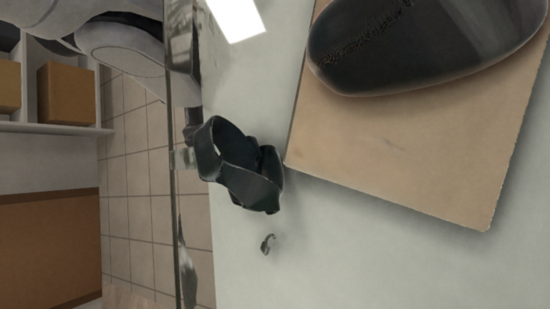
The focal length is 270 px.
the point at (332, 121)-the black watch at (246, 164) closer to camera = point at (332, 121)
camera range to the point at (445, 119) (cm) = 13.2
the point at (474, 212) depth (cm) = 12.5
the point at (56, 40) distance from viewpoint (cm) = 51.8
estimated 3D distance, the black watch at (246, 164) to the point at (490, 119) (cm) = 14.9
camera-to-point at (490, 119) distance (cm) = 12.2
the point at (359, 26) distance from lens (cm) = 12.4
the point at (339, 16) depth (cm) = 13.1
